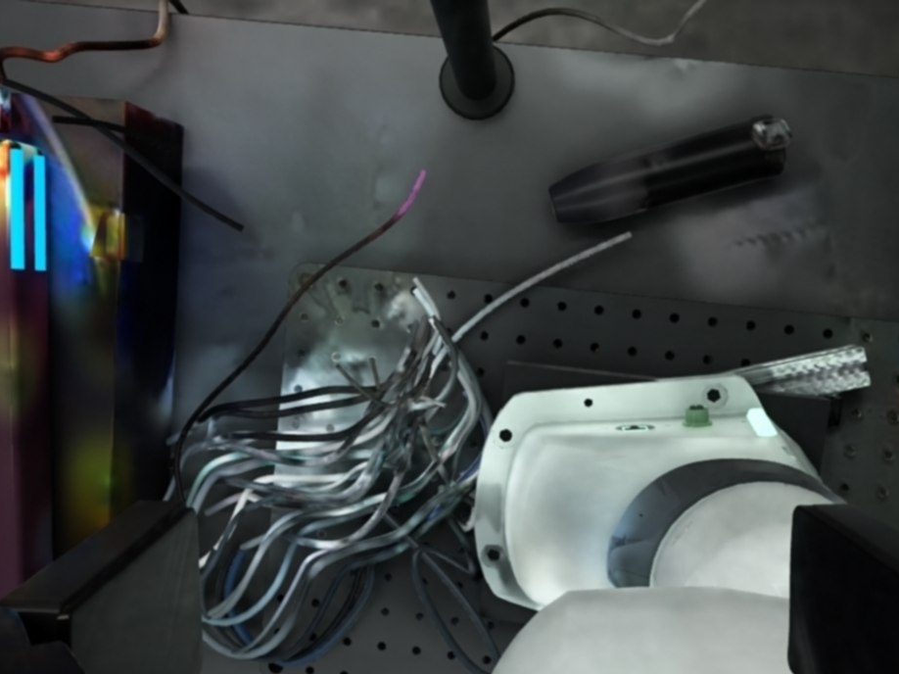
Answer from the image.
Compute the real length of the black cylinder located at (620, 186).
151mm.
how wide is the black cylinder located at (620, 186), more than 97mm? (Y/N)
N.
